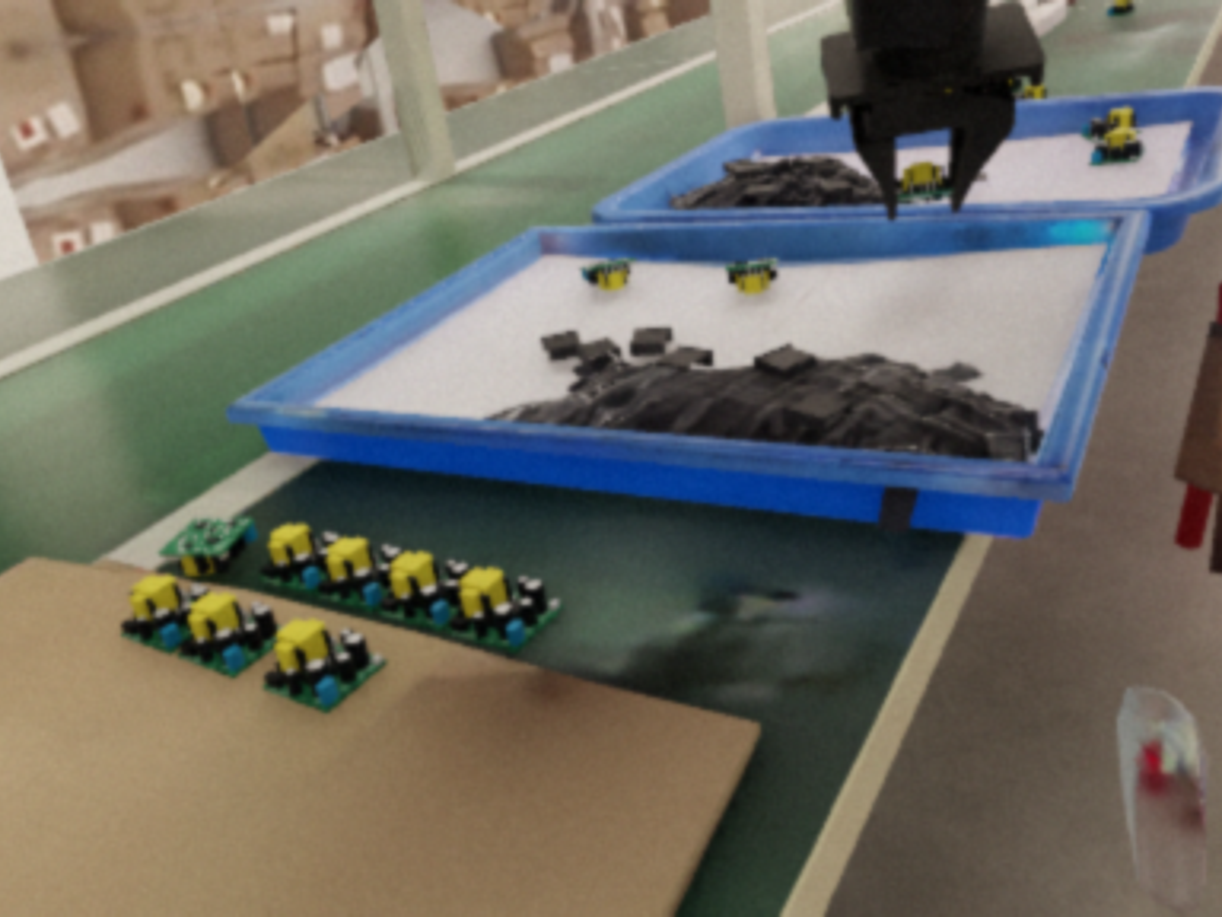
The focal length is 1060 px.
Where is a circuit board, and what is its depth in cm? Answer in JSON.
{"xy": [504, 612], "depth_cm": 40.5}
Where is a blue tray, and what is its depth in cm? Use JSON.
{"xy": [730, 472], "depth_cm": 45.9}
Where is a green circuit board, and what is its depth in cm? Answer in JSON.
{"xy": [189, 549], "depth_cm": 49.4}
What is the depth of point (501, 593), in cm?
42.1
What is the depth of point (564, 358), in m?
0.65
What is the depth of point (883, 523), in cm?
40.7
